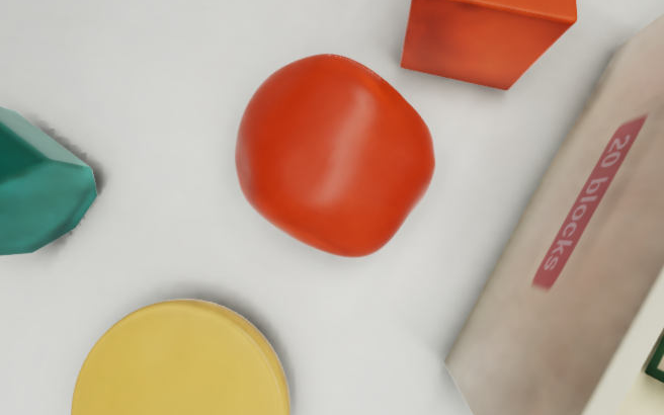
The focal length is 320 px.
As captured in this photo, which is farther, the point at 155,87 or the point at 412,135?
the point at 155,87

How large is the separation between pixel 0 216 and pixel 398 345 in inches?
5.33

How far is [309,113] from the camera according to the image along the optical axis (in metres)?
0.077

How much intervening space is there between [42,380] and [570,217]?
19.6 cm

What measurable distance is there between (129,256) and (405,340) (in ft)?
0.365

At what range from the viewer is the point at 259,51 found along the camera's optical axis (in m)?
0.131

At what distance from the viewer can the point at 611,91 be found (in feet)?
0.326

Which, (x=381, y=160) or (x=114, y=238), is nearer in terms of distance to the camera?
(x=381, y=160)

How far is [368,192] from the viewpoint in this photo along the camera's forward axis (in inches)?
3.09

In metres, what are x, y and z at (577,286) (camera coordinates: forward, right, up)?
(0.068, 0.054, -0.017)

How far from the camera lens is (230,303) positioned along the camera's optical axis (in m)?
0.125

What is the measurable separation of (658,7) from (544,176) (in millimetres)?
74

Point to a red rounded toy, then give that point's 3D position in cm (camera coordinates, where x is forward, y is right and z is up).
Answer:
(304, 146), at (7.7, -0.6, 1.4)

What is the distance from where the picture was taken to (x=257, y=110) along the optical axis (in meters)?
0.085

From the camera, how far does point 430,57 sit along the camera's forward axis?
0.358ft

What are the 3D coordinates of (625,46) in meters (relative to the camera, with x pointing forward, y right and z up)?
(0.108, 0.101, 0.056)

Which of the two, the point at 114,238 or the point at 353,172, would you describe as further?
the point at 114,238

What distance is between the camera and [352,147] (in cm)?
7.6
